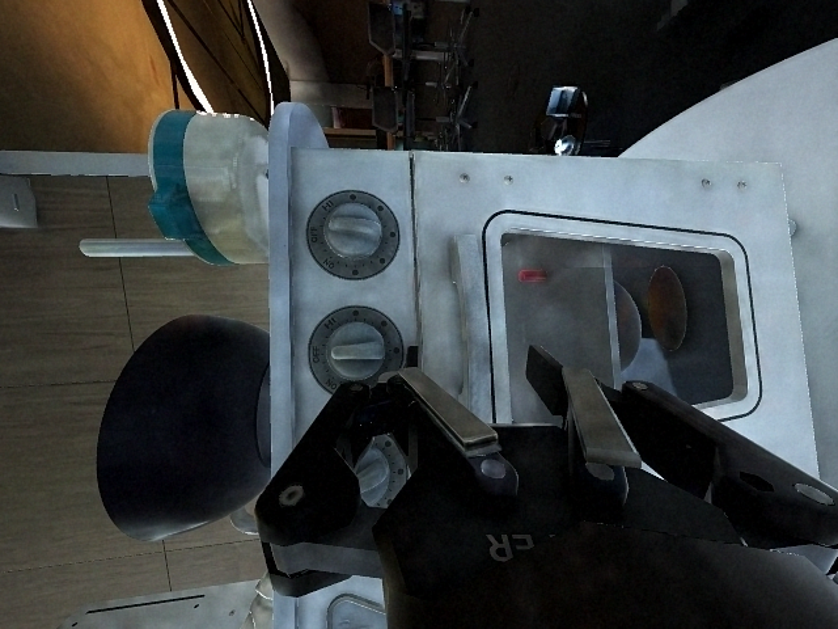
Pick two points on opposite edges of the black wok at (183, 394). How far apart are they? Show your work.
Real span ≈ 14.7 cm
Endpoints: (183, 316), (183, 533)
Apparent span = 533 − 316 = 217 px
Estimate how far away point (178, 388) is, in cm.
16.9
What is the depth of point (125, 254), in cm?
39.4
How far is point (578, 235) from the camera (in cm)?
19.2
